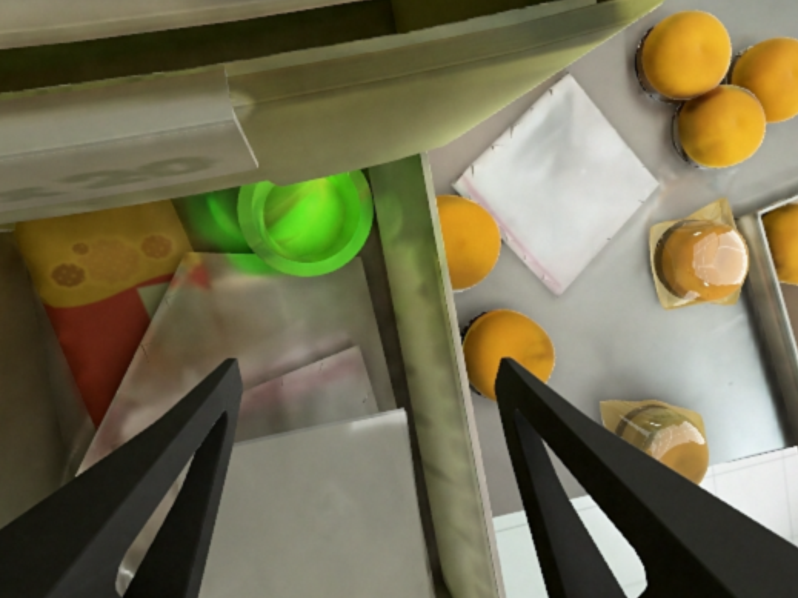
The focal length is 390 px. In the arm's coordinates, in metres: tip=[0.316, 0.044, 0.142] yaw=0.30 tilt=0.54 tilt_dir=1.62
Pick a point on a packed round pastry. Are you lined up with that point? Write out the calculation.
Packed round pastry: pixel (714, 266)
Where the gripper would land: (336, 312)
Error right in the picture ≈ 0.373 m
Error up in the picture ≈ 0.019 m
Picture right, in the arm's axes = (cos(yaw), sin(yaw)) = (cos(0.30), sin(0.30)) = (0.955, 0.296)
Picture up, in the arm's axes = (-sin(yaw), cos(yaw)) = (-0.296, 0.955)
Move = error right * picture right + error up * picture up = 0.373 * (0.955, 0.296) + 0.019 * (-0.296, 0.955) = (0.351, 0.129) m
Goal = tip + move = (0.316, 0.044) + (0.351, 0.129) = (0.667, 0.173) m
Length of the move = sqrt(0.351^2 + 0.129^2) = 0.374 m
Lined up (within 0.02 m)? 0.374 >= 0.02, so no
